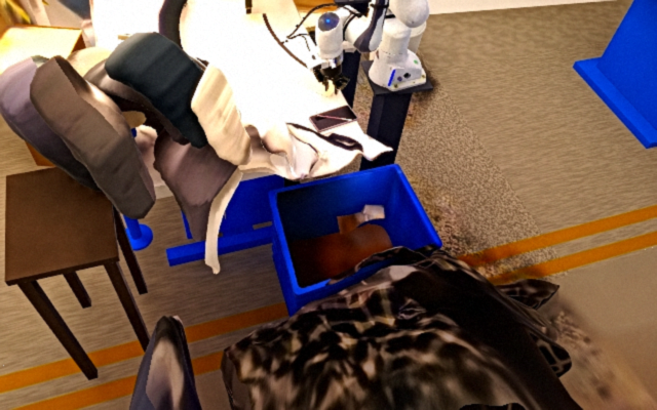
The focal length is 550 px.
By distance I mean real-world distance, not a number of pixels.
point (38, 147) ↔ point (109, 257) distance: 1 foot
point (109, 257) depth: 5 feet
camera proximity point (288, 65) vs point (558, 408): point (558, 408)
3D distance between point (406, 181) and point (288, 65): 2 feet
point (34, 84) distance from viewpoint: 4 feet
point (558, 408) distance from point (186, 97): 5 feet
